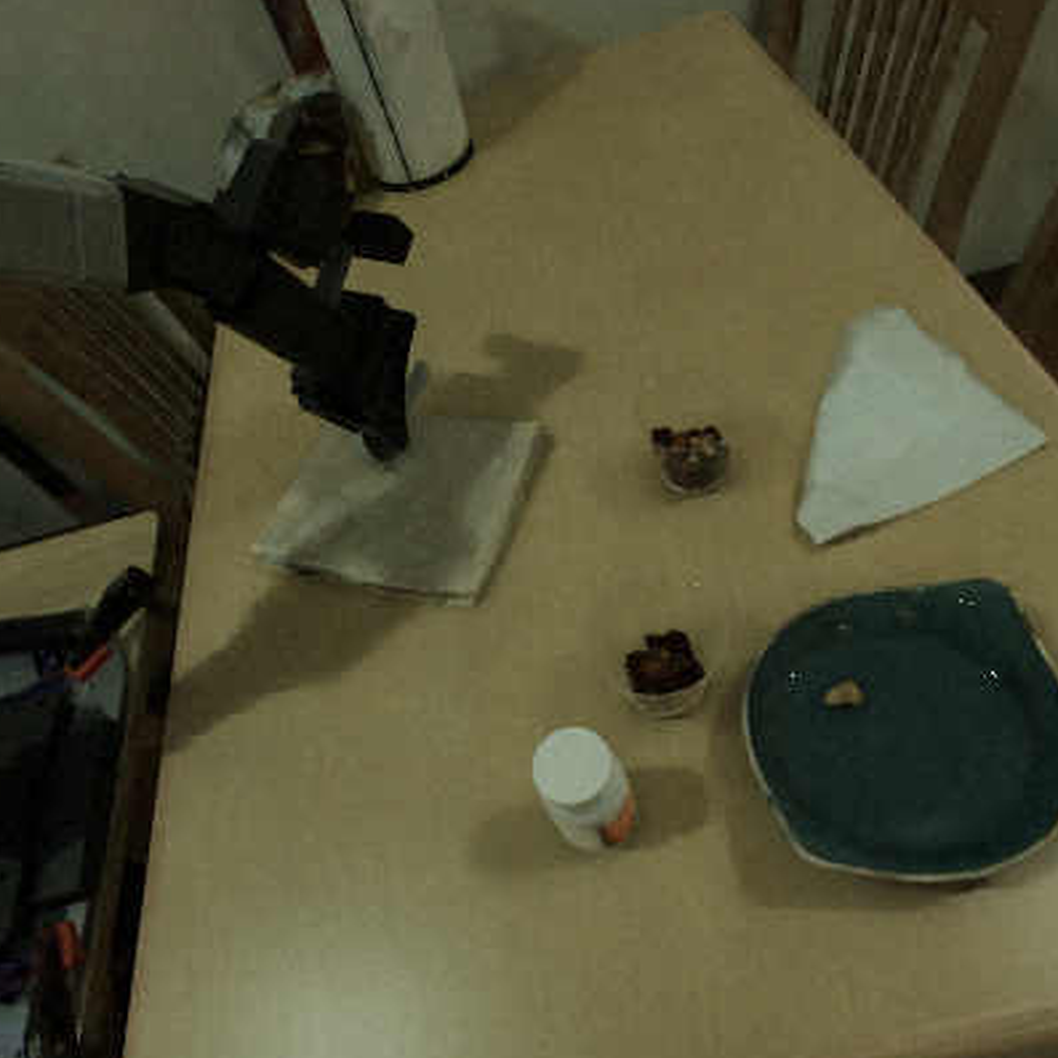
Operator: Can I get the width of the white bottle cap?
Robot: 1.8 in
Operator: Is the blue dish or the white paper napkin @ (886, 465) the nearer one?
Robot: The blue dish
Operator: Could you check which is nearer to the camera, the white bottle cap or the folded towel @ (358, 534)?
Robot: The white bottle cap
